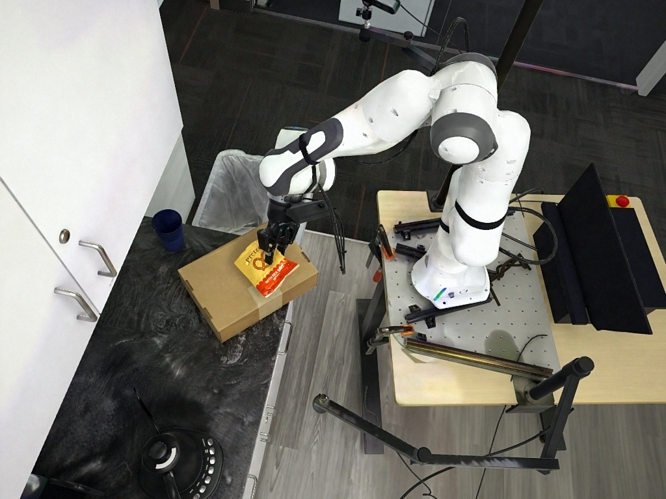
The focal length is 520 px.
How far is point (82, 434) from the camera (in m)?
1.25
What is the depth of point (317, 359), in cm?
228.9
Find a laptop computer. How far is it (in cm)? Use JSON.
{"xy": [609, 268], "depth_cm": 126.5}
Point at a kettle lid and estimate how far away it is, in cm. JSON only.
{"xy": [159, 447], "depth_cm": 104.2}
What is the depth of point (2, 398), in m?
0.68
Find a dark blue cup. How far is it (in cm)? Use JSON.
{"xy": [172, 225], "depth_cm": 151.0}
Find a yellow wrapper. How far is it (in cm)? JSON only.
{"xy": [252, 266], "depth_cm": 135.2}
